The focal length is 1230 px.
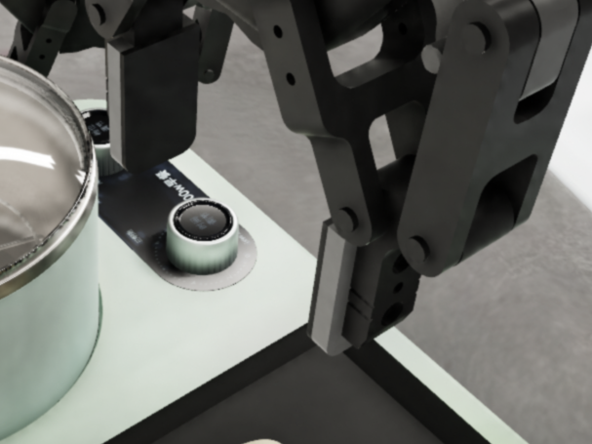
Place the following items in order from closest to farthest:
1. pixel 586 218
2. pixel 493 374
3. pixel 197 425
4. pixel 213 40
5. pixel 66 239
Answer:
pixel 66 239, pixel 197 425, pixel 213 40, pixel 493 374, pixel 586 218

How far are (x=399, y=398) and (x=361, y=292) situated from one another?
0.290m

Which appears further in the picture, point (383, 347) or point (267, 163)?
point (267, 163)

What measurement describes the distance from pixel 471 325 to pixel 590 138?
0.600 feet

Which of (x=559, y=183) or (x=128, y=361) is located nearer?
(x=128, y=361)

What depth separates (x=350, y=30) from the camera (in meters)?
0.223

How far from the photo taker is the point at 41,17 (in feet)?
1.759

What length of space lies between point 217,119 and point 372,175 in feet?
1.692

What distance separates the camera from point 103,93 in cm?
74.9

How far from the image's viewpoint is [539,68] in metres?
0.196

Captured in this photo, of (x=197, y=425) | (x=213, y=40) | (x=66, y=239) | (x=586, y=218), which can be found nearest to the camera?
(x=66, y=239)

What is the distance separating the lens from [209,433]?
20.20 inches

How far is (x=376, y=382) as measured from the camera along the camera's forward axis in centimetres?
54.1

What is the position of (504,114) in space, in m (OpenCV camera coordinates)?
(0.034, -0.017, 0.198)

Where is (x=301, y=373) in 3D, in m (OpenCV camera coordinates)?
(0.003, 0.067, 0.542)

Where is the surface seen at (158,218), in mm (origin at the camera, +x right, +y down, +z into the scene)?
(-66, -2, 590)

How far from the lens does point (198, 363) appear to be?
0.526 meters

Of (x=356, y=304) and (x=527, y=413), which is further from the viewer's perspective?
(x=527, y=413)

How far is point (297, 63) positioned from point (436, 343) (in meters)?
0.418

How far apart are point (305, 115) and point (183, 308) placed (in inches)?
13.11

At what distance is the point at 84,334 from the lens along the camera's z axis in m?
0.508

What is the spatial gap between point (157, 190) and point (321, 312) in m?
0.353

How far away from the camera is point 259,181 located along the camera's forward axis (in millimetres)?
702
